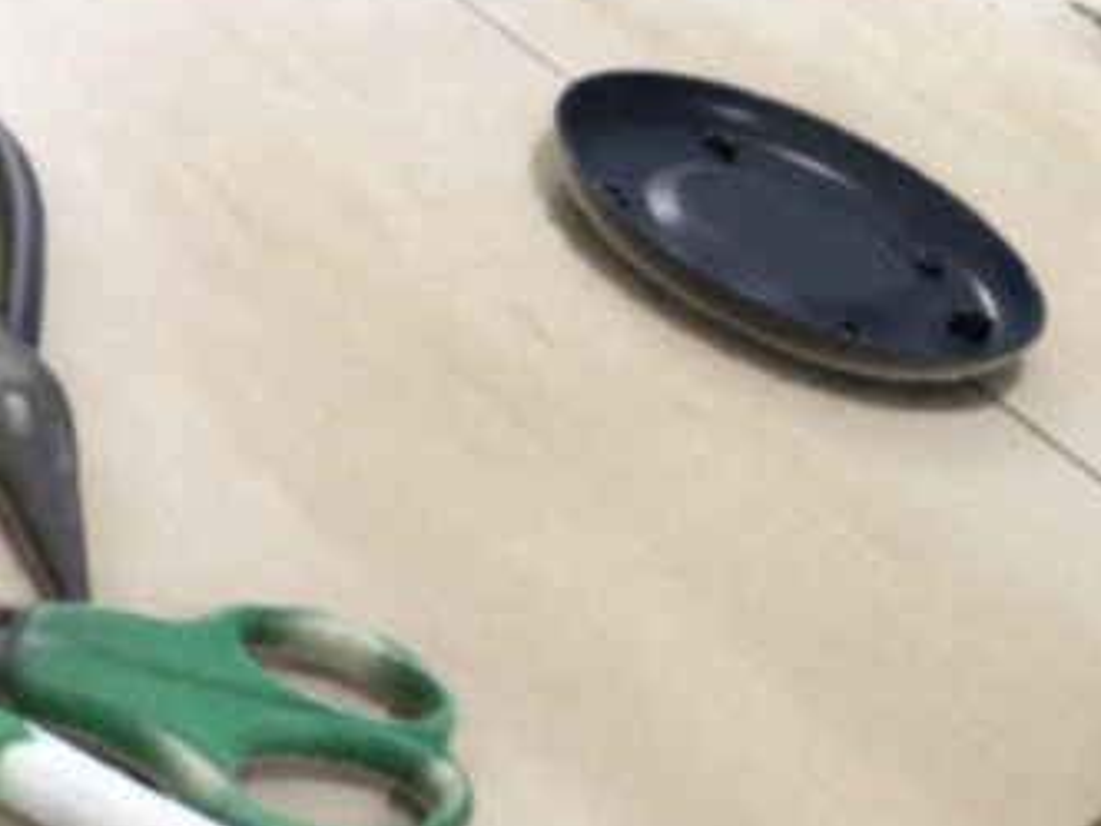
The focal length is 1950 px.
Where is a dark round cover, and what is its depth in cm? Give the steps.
Position in the image: (777, 194)
Opposite edges: (554, 108), (1031, 347)
Size in the image = sqrt((1031 - 554)^2 + (347 - 108)^2) = 534 px
Physical size: about 15.0 cm
Depth = focal length * physical size / size in the image = 1950 * 15.0 / 534 = 54.8 cm
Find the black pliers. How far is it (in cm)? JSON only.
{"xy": [44, 466], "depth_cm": 34.1}
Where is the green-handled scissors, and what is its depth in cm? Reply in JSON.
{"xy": [94, 665], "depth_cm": 30.3}
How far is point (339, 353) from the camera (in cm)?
42.4
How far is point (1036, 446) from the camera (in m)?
0.512
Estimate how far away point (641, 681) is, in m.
0.366
